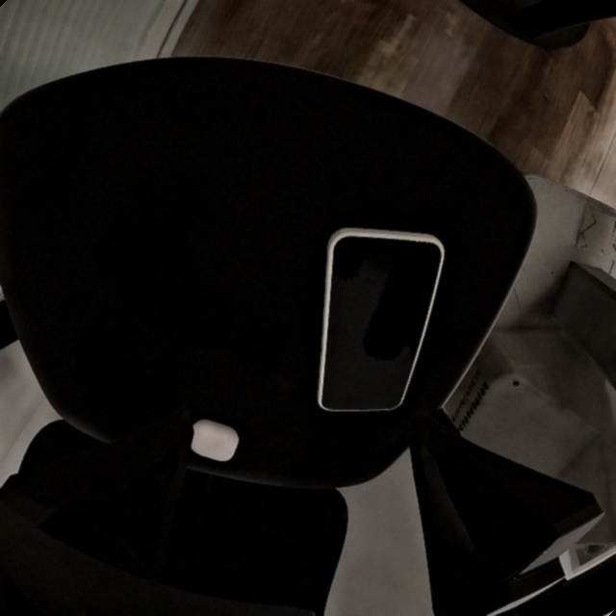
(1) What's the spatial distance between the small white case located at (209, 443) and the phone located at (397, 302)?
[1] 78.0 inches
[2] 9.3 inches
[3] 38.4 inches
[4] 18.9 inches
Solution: [2] 9.3 inches
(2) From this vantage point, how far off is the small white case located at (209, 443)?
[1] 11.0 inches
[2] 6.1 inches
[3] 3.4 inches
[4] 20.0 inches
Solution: [1] 11.0 inches
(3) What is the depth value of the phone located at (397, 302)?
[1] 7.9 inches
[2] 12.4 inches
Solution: [1] 7.9 inches
